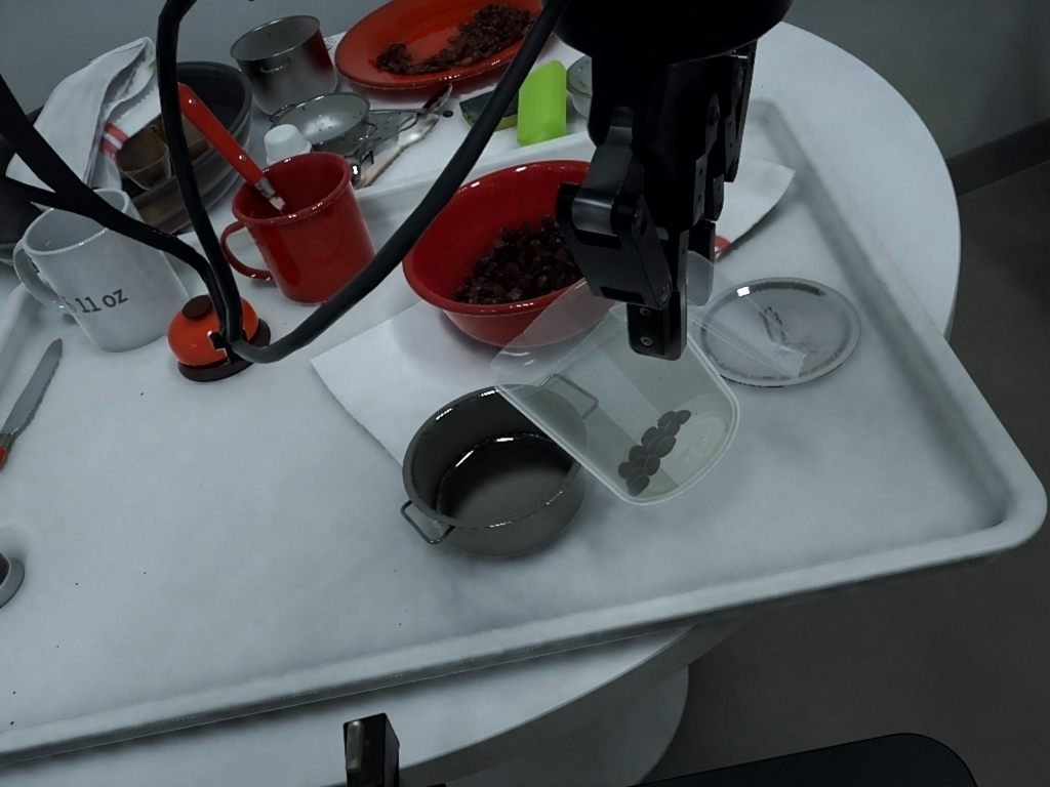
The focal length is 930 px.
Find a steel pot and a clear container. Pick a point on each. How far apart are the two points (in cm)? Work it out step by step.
Steel pot: pixel (494, 488), depth ~ 53.2 cm
Clear container: pixel (663, 414), depth ~ 38.2 cm
Offset in the image plane ~ 8.7 cm
Depth offset = 53.2 - 38.2 = 15.0 cm
Total distance = sqrt(offset in the image plane**2 + depth offset**2) = sqrt(8.7**2 + 15.0**2) = 17.3 cm
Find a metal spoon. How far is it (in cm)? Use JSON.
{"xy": [423, 124], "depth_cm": 87.6}
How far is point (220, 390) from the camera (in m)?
0.66
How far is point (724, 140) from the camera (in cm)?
31.9
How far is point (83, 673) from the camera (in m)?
0.51
